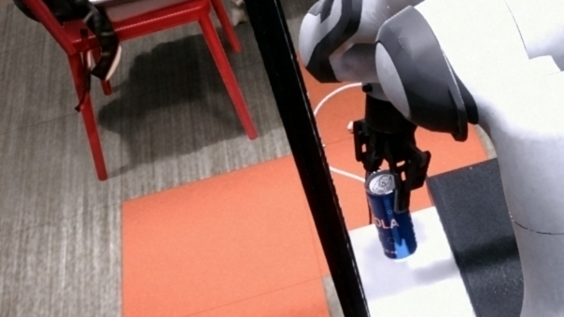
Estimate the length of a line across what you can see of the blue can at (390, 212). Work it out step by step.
True span ≈ 13.9 cm
Opposite edges: (378, 170), (404, 260)
Span in the image = √((404 - 378)² + (260 - 170)²) = 94 px
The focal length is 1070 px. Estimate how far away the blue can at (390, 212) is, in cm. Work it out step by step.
Depth = focal length · true span / span in the image = 1070 · 13.9 / 94 = 158.2 cm
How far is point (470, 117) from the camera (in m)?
0.874
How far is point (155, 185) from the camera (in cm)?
302.3
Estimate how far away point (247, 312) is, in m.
2.577
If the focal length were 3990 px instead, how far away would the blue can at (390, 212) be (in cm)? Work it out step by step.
Depth = focal length · true span / span in the image = 3990 · 13.9 / 94 = 590.0 cm
